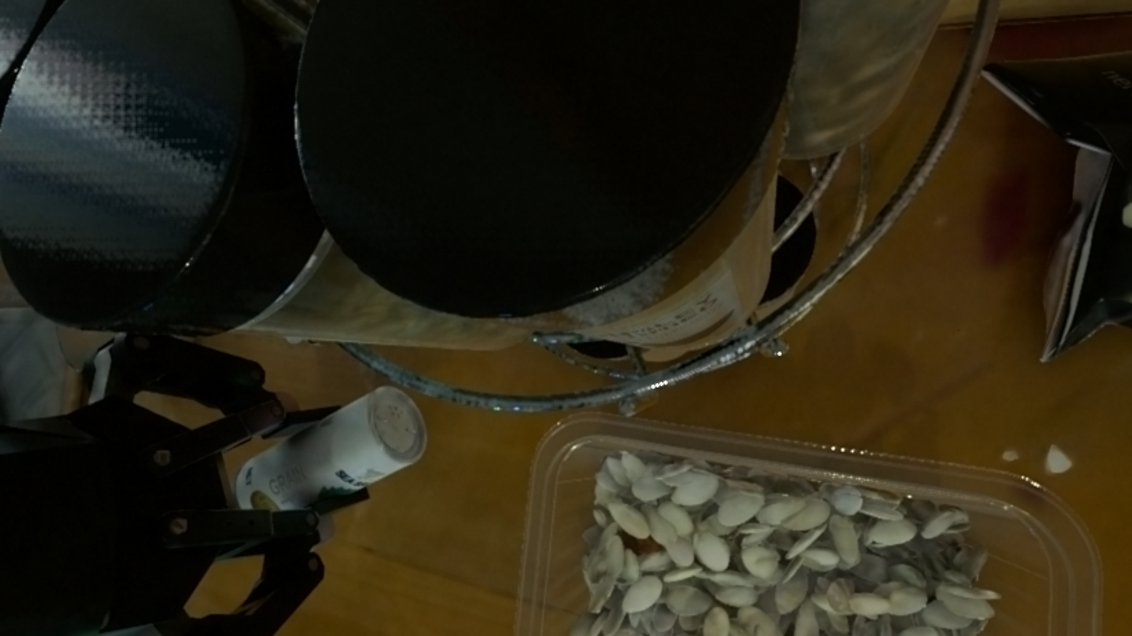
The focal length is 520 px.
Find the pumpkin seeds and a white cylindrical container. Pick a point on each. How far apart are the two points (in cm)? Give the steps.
Pumpkin seeds: at (602, 599), depth ≈ 22.0 cm
White cylindrical container: at (285, 470), depth ≈ 25.4 cm
Offset across the image ≈ 15.9 cm
Depth offset = 25.4 - 22.0 = 3.4 cm
Straight-line distance = sqrt(offset across the image^2 + depth offset^2) = sqrt(15.9^2 + 3.4^2) = 16.3 cm
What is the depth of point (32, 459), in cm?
14.5
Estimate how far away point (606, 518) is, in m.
0.24
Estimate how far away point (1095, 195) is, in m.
0.18
